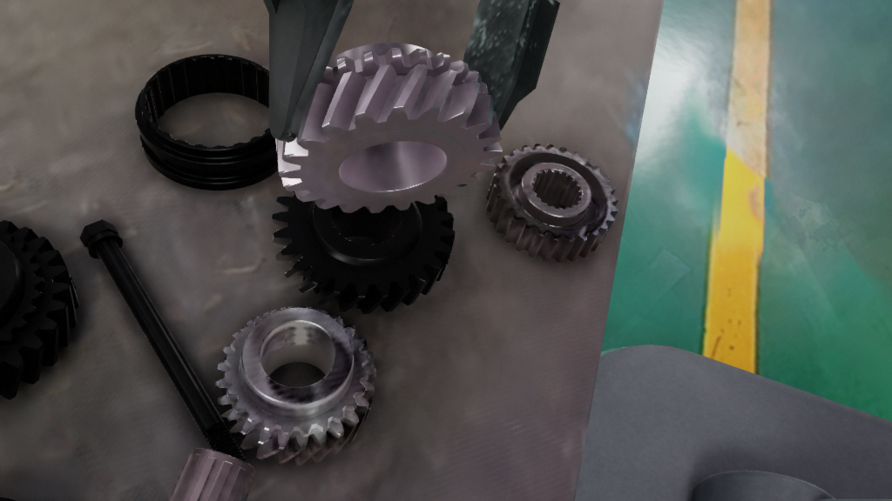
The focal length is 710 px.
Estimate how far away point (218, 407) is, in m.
0.25
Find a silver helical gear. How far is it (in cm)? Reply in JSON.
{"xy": [337, 404], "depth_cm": 23.2}
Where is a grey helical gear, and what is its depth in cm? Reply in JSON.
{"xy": [392, 108], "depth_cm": 16.3}
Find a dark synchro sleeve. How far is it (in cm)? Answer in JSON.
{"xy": [204, 172], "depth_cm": 29.6}
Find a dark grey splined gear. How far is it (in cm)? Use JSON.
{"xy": [565, 185], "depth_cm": 32.5}
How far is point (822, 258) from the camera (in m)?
1.38
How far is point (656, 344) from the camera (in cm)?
119.0
